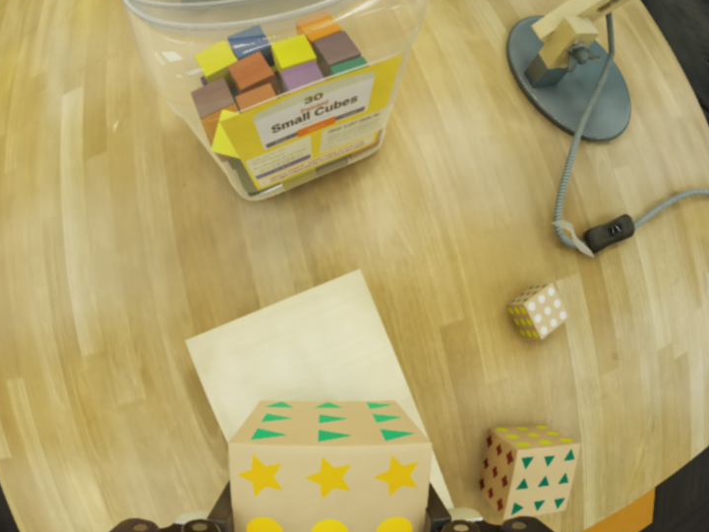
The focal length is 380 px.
- Pick the nearer of the black inline switch seen at x=623, y=226 and the clear jar seen at x=304, y=9.
a. the black inline switch
b. the clear jar
- b.
- Which is more close to camera, the desk lamp seen at x=567, y=55 or point x=134, y=106?
a. point x=134, y=106
b. the desk lamp seen at x=567, y=55
- b.
- Report the point-to-point distance between point x=477, y=260 and the desk lamp seen at x=567, y=55.
a. 18.6 centimetres
b. 36.6 centimetres
- a.
- Judging from the image, how far is the clear jar seen at x=304, y=9 from the black inline switch seen at x=623, y=226?
a. 17.5 centimetres
b. 30.2 centimetres
- b.
- Guess how far point x=62, y=530 is from the lens.
a. 22.5 centimetres
b. 39.9 centimetres
- a.
- How far back from the lens is point x=427, y=385?
a. 26.6 centimetres
b. 6.2 centimetres
c. 12.8 centimetres
- a.
- camera to point x=477, y=260 distance pls
a. 53.4 centimetres
b. 14.6 centimetres
c. 28.0 centimetres
d. 7.7 centimetres
- c.
- how far away is point x=79, y=181 from the camera in this shot
a. 77.1 centimetres
b. 45.5 centimetres
c. 26.9 centimetres
- c.
